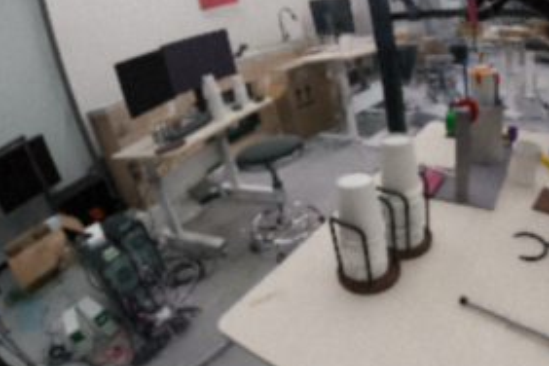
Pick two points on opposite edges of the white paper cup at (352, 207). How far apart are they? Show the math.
Physical size ≈ 5.9 cm
Opposite edges: (338, 211), (379, 202)
Size in the image = sqrt((379 - 338)^2 + (211 - 202)^2) = 42 px
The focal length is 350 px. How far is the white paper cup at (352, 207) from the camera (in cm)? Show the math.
Depth = focal length * physical size / size in the image = 350 * 5.9 / 42 = 49.2 cm
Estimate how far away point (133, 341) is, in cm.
134.4
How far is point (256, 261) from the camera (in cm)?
169.2
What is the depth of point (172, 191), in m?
1.88
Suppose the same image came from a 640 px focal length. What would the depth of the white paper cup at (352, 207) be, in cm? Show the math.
Depth = focal length * physical size / size in the image = 640 * 5.9 / 42 = 89.9 cm
